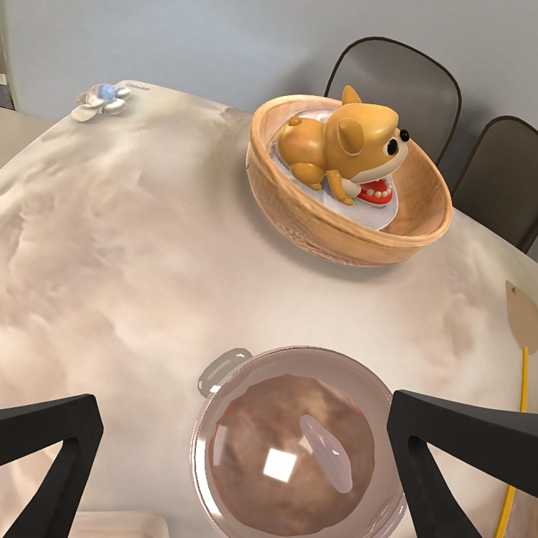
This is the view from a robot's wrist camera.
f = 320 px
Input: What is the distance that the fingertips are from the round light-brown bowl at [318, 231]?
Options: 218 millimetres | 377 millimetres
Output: 218 millimetres
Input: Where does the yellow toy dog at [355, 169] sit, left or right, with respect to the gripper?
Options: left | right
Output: right
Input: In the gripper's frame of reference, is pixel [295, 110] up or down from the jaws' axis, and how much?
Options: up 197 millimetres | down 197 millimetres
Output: up 197 millimetres
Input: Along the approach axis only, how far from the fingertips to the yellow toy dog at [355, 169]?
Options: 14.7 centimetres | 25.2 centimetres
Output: 25.2 centimetres
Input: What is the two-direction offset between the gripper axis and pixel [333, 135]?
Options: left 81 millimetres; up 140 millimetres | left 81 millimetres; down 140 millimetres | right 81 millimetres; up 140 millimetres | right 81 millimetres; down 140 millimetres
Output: right 81 millimetres; up 140 millimetres
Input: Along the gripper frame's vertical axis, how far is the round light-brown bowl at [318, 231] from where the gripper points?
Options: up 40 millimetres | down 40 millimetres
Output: up 40 millimetres
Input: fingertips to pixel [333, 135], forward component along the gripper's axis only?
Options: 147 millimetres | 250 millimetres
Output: 250 millimetres
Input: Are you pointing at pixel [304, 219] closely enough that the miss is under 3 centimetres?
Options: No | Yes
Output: No
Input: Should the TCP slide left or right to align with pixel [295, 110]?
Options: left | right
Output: right
